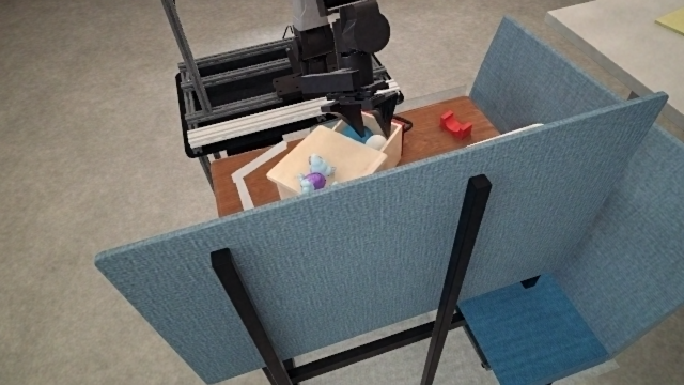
**Question:** Find the distance between the red arch block at (x=460, y=129) and the camera. Measure in cm. No need to be exact. Just the number.
**Answer:** 88

**Question:** Measure how far the red arch block at (x=460, y=129) and point (x=234, y=278) are from each other. Measure in cm. No need to be exact. Just the number.
**Answer:** 58

**Question:** Guess how far point (x=11, y=152) is from the lens. Measure in cm. No need to be exact. Just the number.
**Answer:** 197

